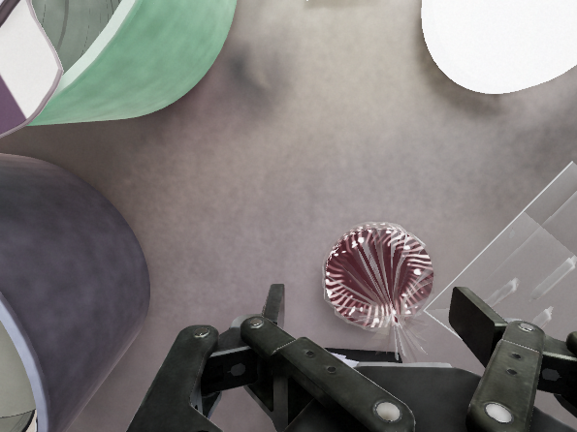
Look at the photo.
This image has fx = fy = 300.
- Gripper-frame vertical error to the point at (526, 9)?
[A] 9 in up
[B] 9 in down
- A
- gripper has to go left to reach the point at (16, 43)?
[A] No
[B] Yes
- B
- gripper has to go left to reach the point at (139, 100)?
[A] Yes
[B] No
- A
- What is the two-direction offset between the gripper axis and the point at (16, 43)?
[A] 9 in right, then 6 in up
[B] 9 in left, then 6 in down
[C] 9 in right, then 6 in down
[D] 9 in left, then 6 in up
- D
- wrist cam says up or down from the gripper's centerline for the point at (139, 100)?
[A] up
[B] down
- A
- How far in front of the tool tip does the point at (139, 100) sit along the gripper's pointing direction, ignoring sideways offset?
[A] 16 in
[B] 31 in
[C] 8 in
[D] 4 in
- C
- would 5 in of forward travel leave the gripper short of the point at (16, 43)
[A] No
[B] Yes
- A
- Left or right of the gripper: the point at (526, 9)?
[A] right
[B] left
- A
